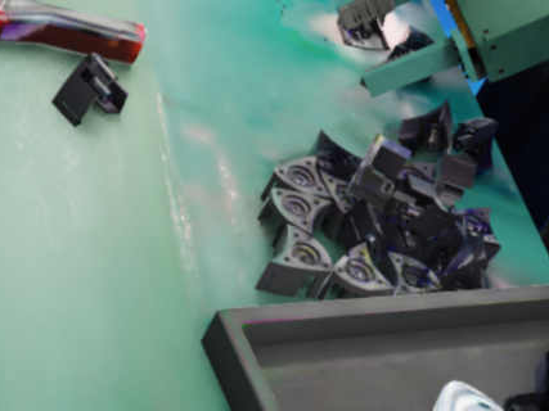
Between point (387, 75) and the housing at (284, 176), the one closer to the camera is point (387, 75).
In camera coordinates, point (499, 13) has a depth of 3.3 feet.
Point (197, 292) and point (248, 93) differ in depth, and the closer of them is point (197, 292).
The Euclidean distance from the housing at (284, 176) to point (316, 361) measures 0.7 feet.
The z-distance from the camera to point (359, 183) is 4.4 feet.
The scene depth at point (174, 254) is 4.2 feet.
A straight line from point (197, 292) to point (387, 75) would be 1.1 feet long.
